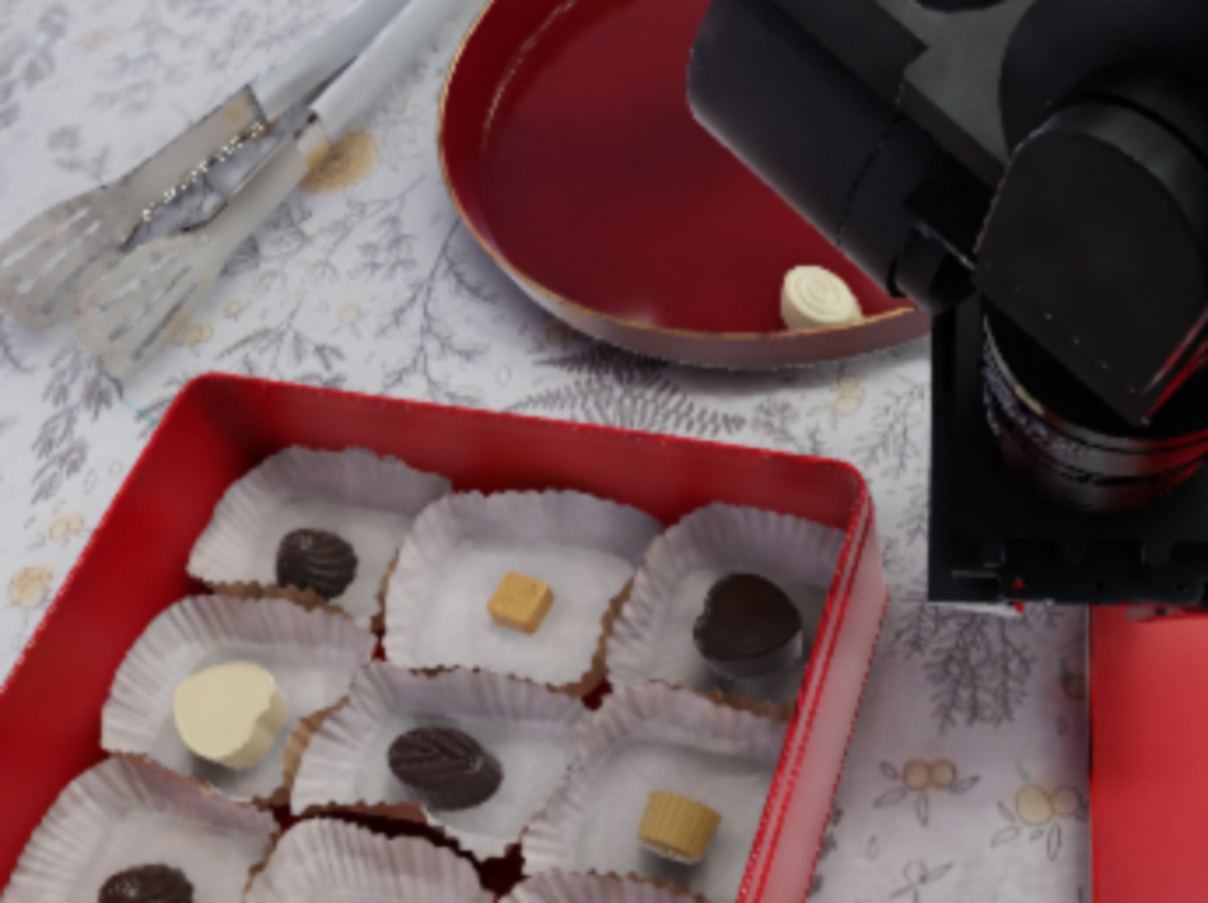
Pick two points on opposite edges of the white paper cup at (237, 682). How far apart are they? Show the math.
Actual size ~ 6.6 cm
Edges: (201, 783), (267, 599)
Size in pixels = sqrt((267 - 201)**2 + (783 - 599)**2) = 195 px
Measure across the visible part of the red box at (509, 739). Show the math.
Actual size ~ 26.0 cm
Edges: (49, 606), (825, 832)
Size in pixels = sqrt((825 - 49)**2 + (832 - 606)**2) = 808 px
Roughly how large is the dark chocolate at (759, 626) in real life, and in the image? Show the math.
Actual size ~ 3.5 cm
Edges: (693, 626), (801, 626)
Size in pixels = 801 - 693 = 108 px
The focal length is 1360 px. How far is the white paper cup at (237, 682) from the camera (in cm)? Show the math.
Depth = focal length * actual size / size in pixels = 1360 * 6.6 / 195 = 46.0 cm
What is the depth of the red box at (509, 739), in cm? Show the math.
Depth = focal length * actual size / size in pixels = 1360 * 26.0 / 808 = 43.8 cm
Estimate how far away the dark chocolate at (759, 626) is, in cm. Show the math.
Depth = focal length * actual size / size in pixels = 1360 * 3.5 / 108 = 44.1 cm
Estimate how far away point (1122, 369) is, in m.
0.189
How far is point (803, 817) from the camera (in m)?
0.388
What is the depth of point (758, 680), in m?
0.448
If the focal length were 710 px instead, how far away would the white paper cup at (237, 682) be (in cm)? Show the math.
Depth = focal length * actual size / size in pixels = 710 * 6.6 / 195 = 24.0 cm
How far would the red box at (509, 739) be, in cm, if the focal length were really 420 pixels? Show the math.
Depth = focal length * actual size / size in pixels = 420 * 26.0 / 808 = 13.5 cm
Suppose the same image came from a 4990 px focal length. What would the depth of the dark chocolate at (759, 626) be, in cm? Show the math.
Depth = focal length * actual size / size in pixels = 4990 * 3.5 / 108 = 161.7 cm
